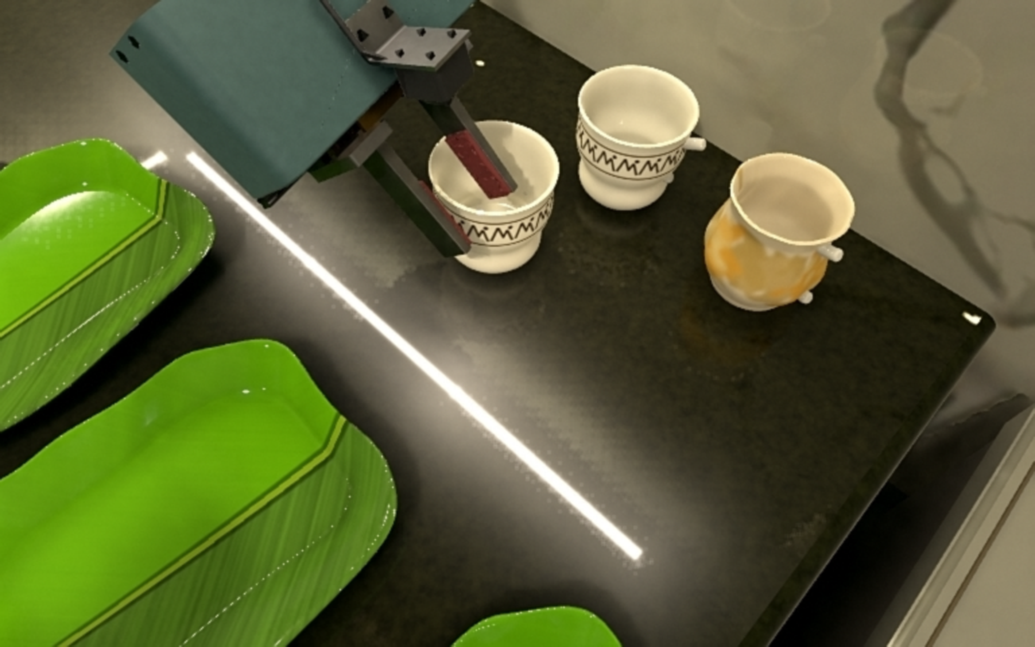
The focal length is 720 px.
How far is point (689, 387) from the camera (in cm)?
37.9
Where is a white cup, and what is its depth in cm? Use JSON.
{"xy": [624, 152], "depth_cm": 39.2}
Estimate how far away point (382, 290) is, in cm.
40.6
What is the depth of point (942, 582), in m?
0.34
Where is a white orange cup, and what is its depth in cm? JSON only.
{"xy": [755, 267], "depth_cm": 36.9}
